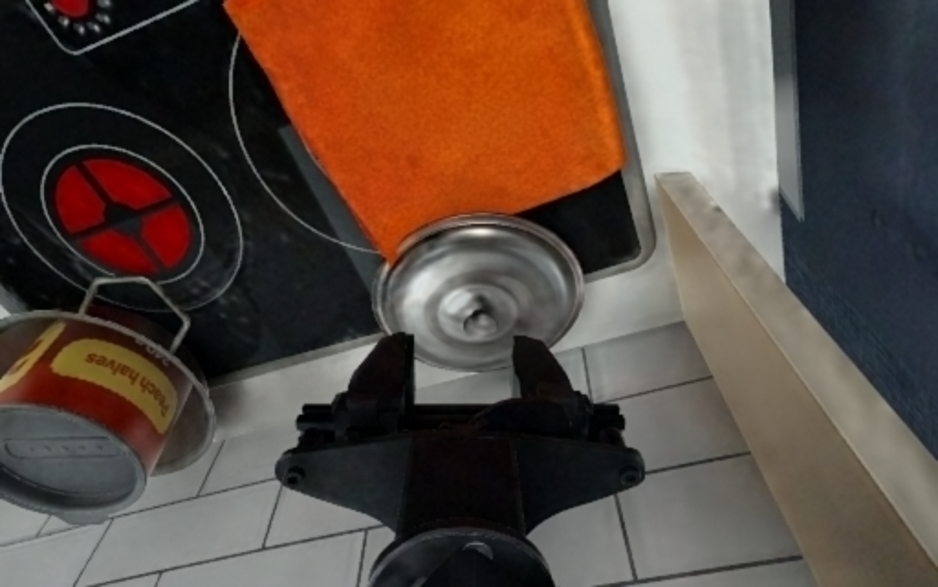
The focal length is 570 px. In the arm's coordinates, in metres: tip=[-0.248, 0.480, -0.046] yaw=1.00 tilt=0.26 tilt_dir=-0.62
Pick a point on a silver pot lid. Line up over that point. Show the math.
Silver pot lid: pixel (539, 279)
Spot straight below the gripper: (464, 331)
Error right in the picture ≈ 0.030 m
Error up in the picture ≈ 0.020 m
Picture right, in the arm's axes = (cos(yaw), sin(yaw)) = (cos(1.00), sin(1.00)) = (0.540, 0.841)
Picture up, in the arm's axes = (-sin(yaw), cos(yaw)) = (-0.841, 0.540)
Move = error right * picture right + error up * picture up = 0.030 * (0.540, 0.841) + 0.020 * (-0.841, 0.540) = (-0.001, 0.036) m
New position = tip + move = (-0.248, 0.480) + (-0.001, 0.036) = (-0.249, 0.516) m
Distance to move = sqrt((-0.001)^2 + 0.036^2) = 0.036 m
Already lined up (within 0.02 m)? 0.036 >= 0.02, so no
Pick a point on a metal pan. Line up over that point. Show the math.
Metal pan: pixel (22, 327)
Spot straight below the gripper: (464, 331)
Error right in the picture ≈ -0.182 m
Error up in the picture ≈ 0.001 m
Picture right, in the arm's axes = (cos(yaw), sin(yaw)) = (cos(1.00), sin(1.00)) = (0.540, 0.841)
Picture up, in the arm's axes = (-sin(yaw), cos(yaw)) = (-0.841, 0.540)
Move = error right * picture right + error up * picture up = -0.182 * (0.540, 0.841) + 0.001 * (-0.841, 0.540) = (-0.099, -0.153) m
New position = tip + move = (-0.248, 0.480) + (-0.099, -0.153) = (-0.347, 0.327) m
Distance to move = sqrt((-0.099)^2 + (-0.153)^2) = 0.182 m
Already lined up (within 0.02 m)? 0.182 >= 0.02, so no
